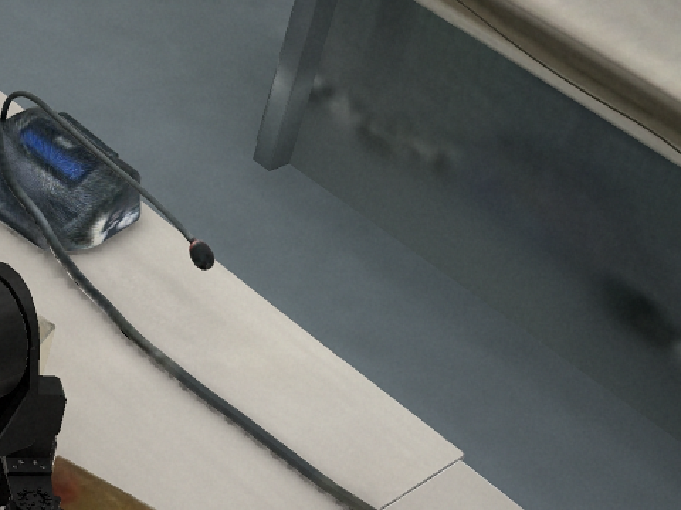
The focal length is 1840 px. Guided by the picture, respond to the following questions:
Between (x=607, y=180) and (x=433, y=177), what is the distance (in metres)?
0.401

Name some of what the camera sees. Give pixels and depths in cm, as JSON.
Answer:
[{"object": "conference microphone", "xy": [91, 174], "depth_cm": 218.6}, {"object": "thick dark cable", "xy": [43, 223], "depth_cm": 213.5}]

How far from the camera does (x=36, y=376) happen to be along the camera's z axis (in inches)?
45.50

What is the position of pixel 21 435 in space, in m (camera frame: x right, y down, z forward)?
(-0.200, 0.114, 1.159)

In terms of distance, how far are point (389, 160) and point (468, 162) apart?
19.6 centimetres

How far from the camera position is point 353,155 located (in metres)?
3.726

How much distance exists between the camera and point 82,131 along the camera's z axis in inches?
88.17

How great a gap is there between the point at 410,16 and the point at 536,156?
0.370 meters

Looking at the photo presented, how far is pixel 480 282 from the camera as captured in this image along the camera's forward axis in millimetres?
3617

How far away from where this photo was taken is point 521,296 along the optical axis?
356.2cm

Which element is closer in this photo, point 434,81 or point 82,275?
point 82,275

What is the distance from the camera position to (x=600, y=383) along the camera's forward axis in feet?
11.485

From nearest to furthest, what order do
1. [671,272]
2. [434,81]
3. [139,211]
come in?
[139,211], [671,272], [434,81]

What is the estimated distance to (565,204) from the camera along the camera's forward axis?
3.428m

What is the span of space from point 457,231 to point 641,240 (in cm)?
41.9

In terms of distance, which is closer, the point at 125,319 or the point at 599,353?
the point at 125,319

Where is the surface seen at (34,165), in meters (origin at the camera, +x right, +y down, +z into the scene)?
(-0.365, -0.107, 2.197)

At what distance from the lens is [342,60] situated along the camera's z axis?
3668 mm
